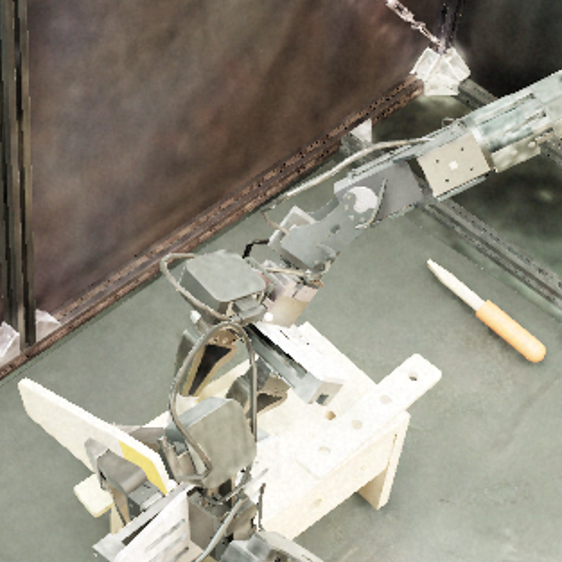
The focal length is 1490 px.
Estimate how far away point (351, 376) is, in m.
1.226
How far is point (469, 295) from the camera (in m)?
1.465
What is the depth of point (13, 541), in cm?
121.5
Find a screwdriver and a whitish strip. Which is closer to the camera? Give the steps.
Screwdriver: at (526, 340), depth ≈ 142.9 cm
Whitish strip: at (392, 386), depth ≈ 121.6 cm
Compare the depths: 121.6 < 142.9
Closer to the camera: whitish strip
